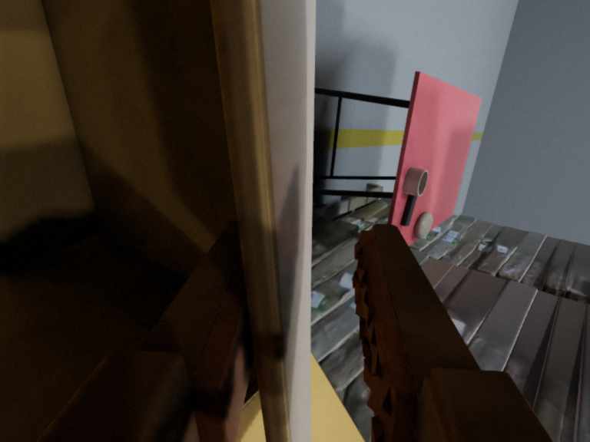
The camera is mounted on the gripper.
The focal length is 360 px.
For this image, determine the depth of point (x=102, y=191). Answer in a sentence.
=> Measured from the camera, point (x=102, y=191) is 32.7 centimetres away.
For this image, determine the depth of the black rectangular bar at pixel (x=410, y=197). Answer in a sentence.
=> Measured from the camera, the black rectangular bar at pixel (x=410, y=197) is 118.6 centimetres away.
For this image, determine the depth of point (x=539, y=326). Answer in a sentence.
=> Measured from the camera, point (x=539, y=326) is 114.8 centimetres away.
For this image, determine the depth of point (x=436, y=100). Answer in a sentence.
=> Measured from the camera, point (x=436, y=100) is 116.6 centimetres away.
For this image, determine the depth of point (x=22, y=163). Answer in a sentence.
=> Measured from the camera, point (x=22, y=163) is 29.2 centimetres away.
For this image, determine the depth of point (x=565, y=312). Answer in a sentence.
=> Measured from the camera, point (x=565, y=312) is 122.6 centimetres away.
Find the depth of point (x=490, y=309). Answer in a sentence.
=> Looking through the camera, point (x=490, y=309) is about 121.3 centimetres away.
